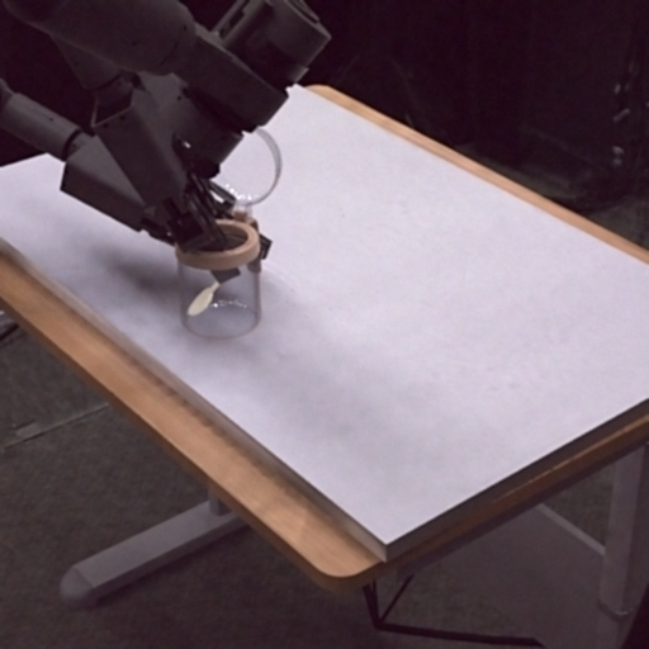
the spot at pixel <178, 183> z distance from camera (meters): 1.40
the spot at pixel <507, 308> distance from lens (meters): 1.57
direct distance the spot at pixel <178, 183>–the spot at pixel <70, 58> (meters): 0.14
